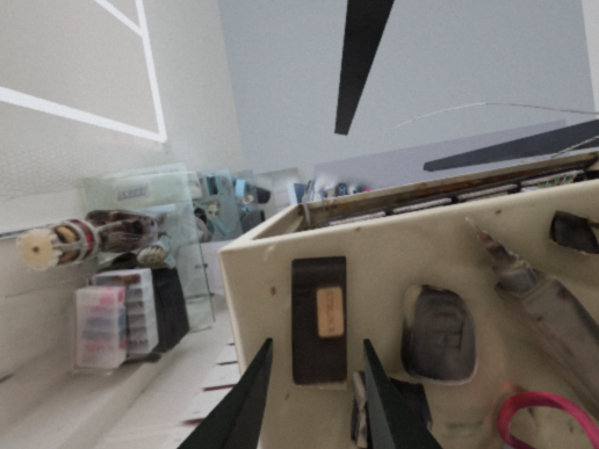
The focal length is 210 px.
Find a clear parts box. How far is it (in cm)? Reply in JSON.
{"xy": [105, 306], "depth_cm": 56.0}
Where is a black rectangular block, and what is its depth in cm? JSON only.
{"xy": [315, 344], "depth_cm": 12.8}
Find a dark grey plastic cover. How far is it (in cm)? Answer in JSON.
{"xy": [445, 346], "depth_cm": 12.3}
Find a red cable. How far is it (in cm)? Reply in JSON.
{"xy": [585, 422], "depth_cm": 10.2}
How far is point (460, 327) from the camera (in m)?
0.12
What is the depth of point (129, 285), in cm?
59.1
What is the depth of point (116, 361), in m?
0.56
